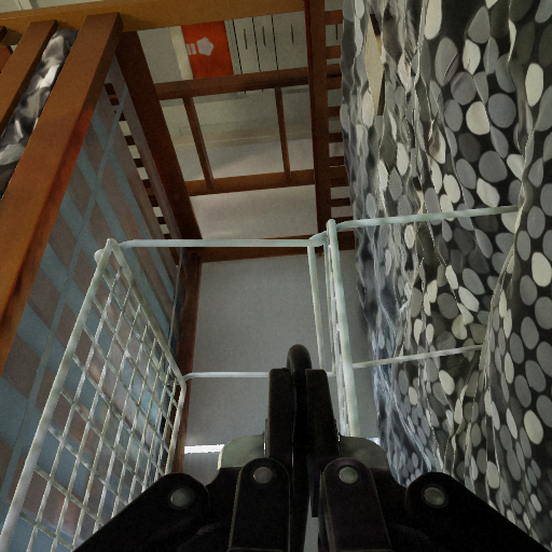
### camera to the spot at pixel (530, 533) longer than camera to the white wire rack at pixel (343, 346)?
Yes

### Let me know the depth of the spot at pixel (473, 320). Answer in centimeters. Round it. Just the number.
60

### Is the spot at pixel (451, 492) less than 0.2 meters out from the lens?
Yes

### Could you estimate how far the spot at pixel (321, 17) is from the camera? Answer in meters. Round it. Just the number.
1.42

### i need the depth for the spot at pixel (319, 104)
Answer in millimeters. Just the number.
1628

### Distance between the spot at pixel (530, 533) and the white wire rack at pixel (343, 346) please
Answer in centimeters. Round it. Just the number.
24

